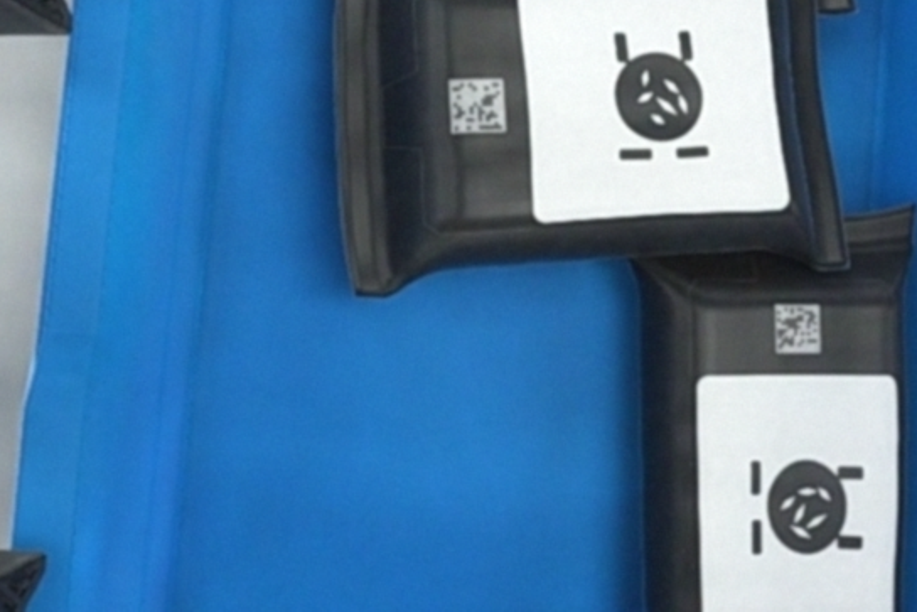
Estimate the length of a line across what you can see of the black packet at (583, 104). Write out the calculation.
True span ~ 12.8 cm
Edges: (335, 120), (822, 90)
Span in pixels = sqrt((822 - 335)**2 + (120 - 90)**2) = 488 px
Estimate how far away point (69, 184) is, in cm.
20.3
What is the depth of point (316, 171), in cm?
27.8
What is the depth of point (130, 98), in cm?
20.9
